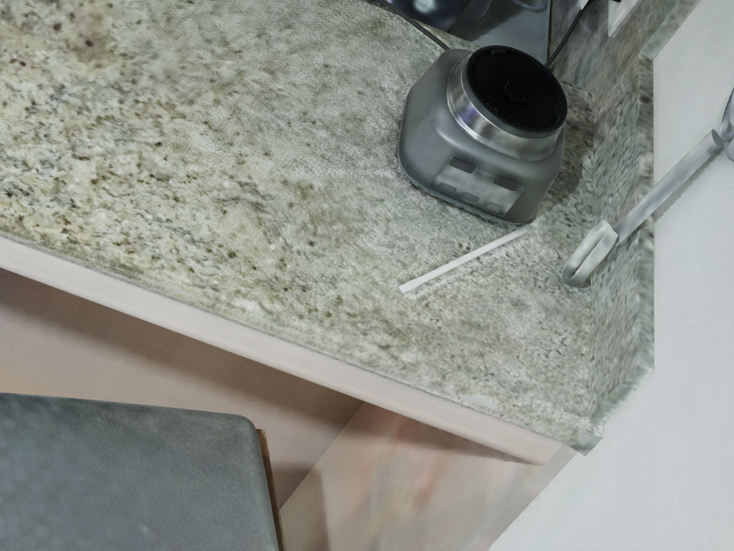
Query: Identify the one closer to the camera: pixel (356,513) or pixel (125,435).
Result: pixel (125,435)
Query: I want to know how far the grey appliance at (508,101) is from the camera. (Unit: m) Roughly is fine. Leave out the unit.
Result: 2.6
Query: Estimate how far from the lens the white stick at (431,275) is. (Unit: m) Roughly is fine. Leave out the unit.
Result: 2.5
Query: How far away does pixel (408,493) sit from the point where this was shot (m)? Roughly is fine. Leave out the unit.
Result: 2.9
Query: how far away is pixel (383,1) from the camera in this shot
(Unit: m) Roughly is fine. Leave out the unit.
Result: 2.8
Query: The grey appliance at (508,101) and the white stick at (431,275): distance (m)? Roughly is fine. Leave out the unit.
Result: 0.2
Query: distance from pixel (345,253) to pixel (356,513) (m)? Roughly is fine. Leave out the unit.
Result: 0.7
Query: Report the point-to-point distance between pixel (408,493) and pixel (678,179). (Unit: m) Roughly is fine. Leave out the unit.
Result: 0.6
